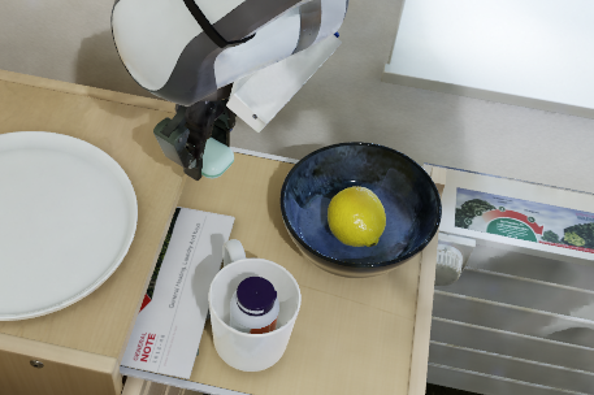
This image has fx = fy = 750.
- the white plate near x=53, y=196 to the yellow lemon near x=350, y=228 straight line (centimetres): 34.6
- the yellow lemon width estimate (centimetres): 6.7
